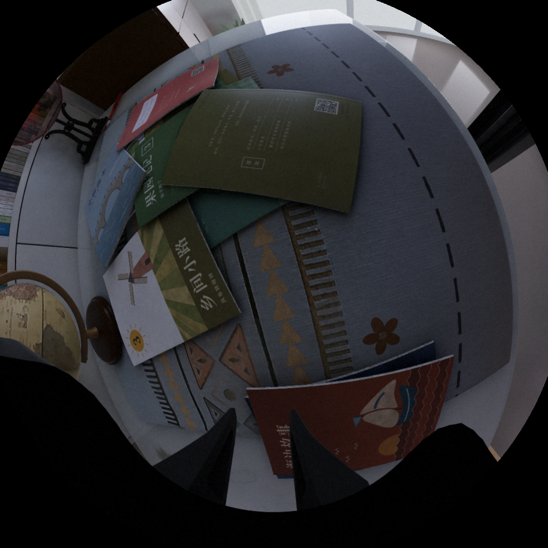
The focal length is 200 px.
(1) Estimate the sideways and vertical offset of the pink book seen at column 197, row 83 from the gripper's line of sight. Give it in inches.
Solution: Left: 4.8 inches, up: 15.3 inches
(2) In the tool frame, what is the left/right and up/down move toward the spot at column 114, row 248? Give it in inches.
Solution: Left: 9.5 inches, up: 4.1 inches
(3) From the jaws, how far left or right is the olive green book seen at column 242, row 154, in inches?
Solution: Left: 1.1 inches
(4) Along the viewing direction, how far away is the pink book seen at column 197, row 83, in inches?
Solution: 8.5 inches
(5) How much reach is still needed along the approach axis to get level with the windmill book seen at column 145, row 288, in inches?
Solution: 5.6 inches
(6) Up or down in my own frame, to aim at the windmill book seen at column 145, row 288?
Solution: Up
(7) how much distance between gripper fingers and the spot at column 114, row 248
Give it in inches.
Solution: 12.1 inches
